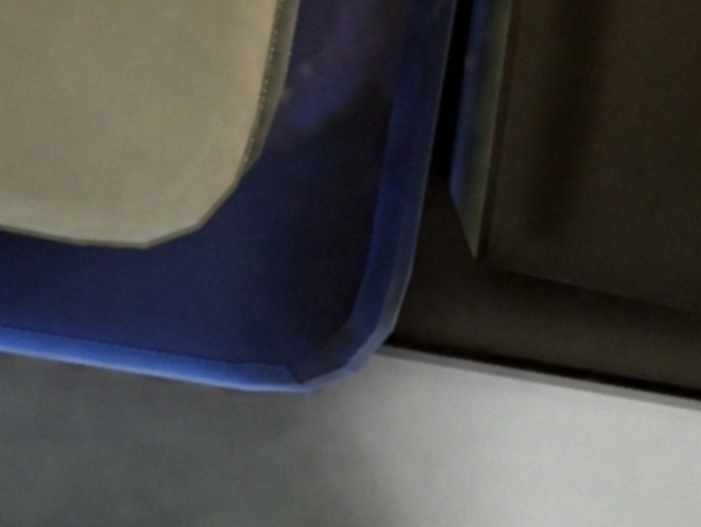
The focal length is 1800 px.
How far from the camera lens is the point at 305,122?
6.17 inches

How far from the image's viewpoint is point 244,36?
0.439ft

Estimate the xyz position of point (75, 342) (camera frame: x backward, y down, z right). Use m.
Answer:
(-0.166, 0.007, -0.026)

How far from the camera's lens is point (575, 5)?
14.6cm

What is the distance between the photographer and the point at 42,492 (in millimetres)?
197

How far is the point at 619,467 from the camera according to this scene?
0.645ft

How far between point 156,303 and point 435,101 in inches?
1.29

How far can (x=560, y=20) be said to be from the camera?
0.15m

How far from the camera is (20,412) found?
0.20 meters

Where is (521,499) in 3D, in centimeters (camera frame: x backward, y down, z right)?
(-19.7, 2.6, 1.9)

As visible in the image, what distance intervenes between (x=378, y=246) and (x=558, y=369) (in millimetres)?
41

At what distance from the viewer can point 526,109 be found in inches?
5.81

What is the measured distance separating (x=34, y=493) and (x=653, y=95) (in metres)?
0.09

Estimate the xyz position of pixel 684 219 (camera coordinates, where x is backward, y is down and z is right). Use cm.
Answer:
(-14.9, -0.4, 2.8)

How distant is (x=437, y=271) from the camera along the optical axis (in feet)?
0.64
